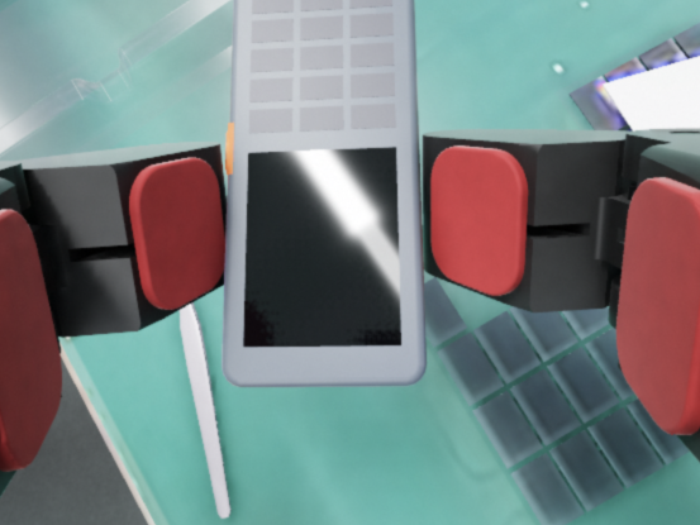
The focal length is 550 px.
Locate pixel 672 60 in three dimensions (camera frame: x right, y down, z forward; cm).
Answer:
(14.8, -9.3, 25.1)

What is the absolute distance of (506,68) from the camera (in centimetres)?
26.3

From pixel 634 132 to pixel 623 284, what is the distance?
39 millimetres

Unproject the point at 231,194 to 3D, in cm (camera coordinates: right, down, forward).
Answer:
(-3.2, -1.8, 14.8)

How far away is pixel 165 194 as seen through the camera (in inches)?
4.93

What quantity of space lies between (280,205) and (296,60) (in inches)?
1.65

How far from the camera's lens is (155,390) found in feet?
0.83

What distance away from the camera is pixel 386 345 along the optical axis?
138mm

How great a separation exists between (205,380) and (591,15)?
248 millimetres

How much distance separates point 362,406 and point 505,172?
0.488 feet

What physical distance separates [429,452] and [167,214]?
15.9 centimetres

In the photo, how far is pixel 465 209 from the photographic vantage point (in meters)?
0.13

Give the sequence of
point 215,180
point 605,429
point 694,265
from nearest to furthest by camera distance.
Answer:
point 694,265 → point 215,180 → point 605,429

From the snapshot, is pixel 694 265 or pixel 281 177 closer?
pixel 694 265

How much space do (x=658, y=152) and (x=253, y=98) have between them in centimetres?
10.3

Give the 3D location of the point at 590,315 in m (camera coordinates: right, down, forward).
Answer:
(0.102, 0.022, 0.234)

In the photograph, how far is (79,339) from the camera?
26.3 centimetres

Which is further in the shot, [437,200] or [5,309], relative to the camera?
[437,200]

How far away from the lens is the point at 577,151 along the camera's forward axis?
115mm

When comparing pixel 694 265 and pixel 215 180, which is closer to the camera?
pixel 694 265

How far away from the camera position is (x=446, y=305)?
24.3cm

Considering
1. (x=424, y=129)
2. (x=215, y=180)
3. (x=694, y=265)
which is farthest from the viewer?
(x=424, y=129)

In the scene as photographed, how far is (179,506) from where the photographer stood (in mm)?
242
